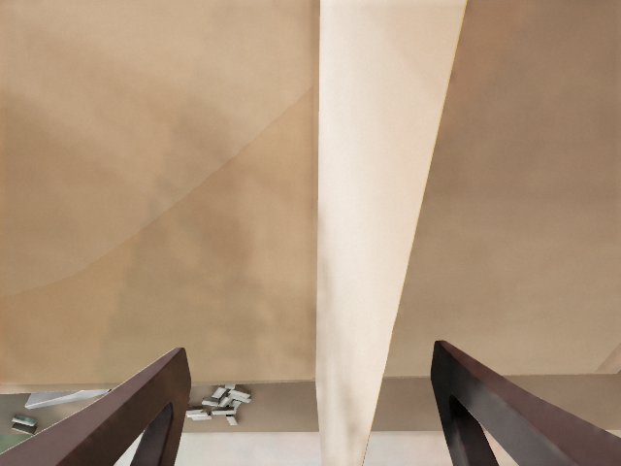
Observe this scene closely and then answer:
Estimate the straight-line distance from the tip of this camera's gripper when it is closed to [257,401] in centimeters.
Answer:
39.3

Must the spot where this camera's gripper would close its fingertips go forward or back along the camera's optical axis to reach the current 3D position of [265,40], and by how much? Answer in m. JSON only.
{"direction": "forward", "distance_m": 0.056}

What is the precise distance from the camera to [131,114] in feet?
0.62

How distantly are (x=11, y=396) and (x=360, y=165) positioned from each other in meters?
0.55

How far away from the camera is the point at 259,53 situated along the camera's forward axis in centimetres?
17.2

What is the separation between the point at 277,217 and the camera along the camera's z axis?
0.23 meters

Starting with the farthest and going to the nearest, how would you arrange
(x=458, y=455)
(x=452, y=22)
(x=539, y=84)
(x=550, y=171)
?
(x=550, y=171) > (x=539, y=84) > (x=458, y=455) > (x=452, y=22)

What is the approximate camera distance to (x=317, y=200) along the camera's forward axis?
22.5 cm

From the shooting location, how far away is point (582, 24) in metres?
0.17

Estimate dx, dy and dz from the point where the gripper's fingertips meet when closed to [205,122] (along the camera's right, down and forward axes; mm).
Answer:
(-53, -93, 80)

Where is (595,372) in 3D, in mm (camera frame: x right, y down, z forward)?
(269, 132, 361)

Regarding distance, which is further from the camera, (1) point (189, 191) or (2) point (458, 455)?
(1) point (189, 191)

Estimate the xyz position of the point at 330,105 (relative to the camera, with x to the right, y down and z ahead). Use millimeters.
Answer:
(7, -46, 138)

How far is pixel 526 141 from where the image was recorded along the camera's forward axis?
20.3cm

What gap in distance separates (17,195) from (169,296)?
110mm

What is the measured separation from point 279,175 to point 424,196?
86 mm

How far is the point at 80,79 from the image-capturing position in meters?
0.18

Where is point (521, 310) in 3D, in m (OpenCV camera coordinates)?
(0.162, 0.059, 0.294)

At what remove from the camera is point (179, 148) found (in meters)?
0.20

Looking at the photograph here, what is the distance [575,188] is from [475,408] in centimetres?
19.4

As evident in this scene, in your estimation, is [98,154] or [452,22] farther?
[98,154]

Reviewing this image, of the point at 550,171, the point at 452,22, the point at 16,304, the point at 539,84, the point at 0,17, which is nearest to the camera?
the point at 452,22

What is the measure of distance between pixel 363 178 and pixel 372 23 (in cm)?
2.9

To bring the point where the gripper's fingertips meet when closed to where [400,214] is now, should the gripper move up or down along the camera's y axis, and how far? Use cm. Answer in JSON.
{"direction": "up", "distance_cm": 4.0}

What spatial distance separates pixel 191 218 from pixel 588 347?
341 mm

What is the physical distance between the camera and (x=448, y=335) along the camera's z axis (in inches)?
12.32
